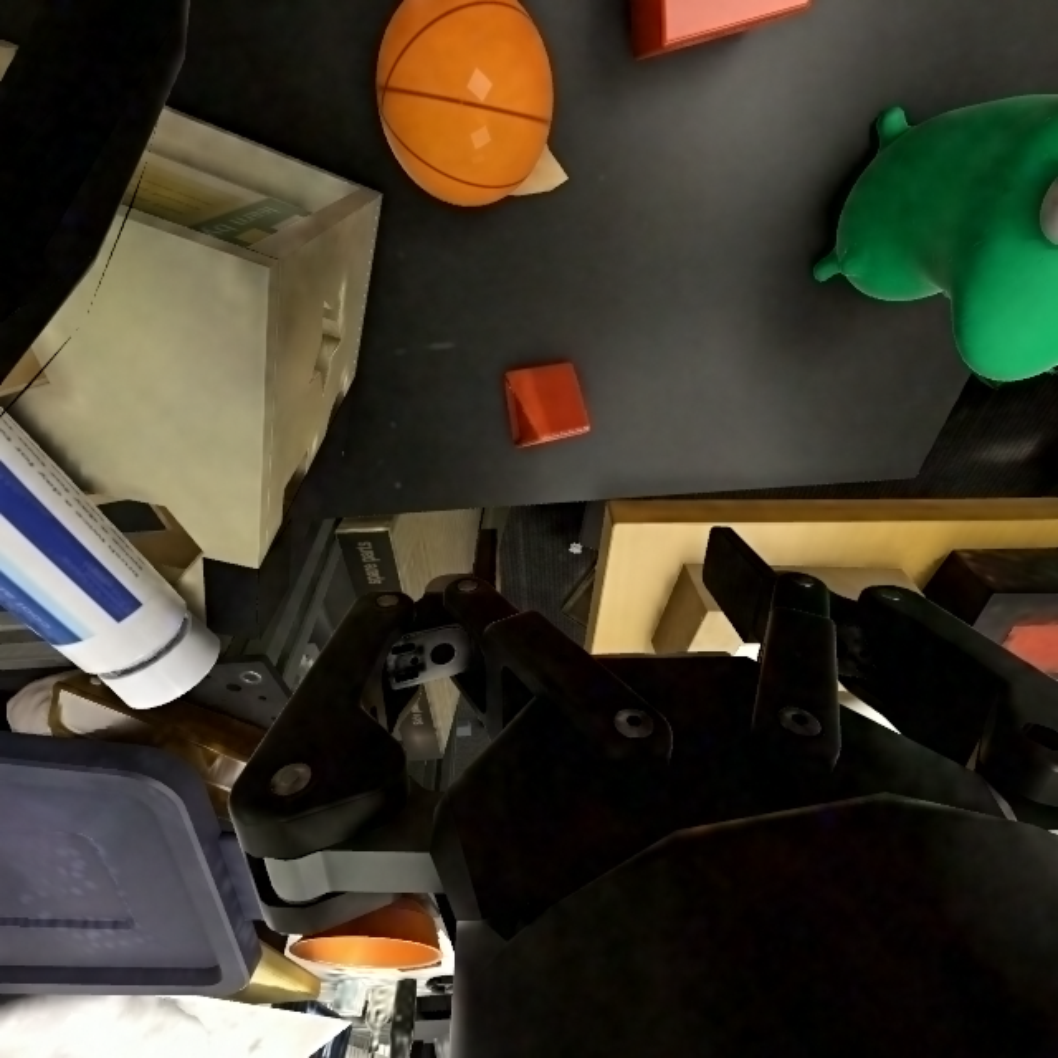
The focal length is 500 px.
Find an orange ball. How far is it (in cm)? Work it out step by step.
Pixel: (445, 118)
Endpoints: (376, 103), (551, 103)
Span in the image = 551 - 376 = 175 px
Real span ≈ 5.9 cm
Depth = focal length × real span / span in the image = 500 × 5.9 / 175 = 16.9 cm
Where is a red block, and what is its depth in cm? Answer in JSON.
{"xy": [548, 419], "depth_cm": 26.0}
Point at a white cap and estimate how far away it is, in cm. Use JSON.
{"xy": [190, 650], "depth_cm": 17.1}
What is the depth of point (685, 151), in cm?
21.7
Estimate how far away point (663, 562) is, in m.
0.339
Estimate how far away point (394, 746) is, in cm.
7.6
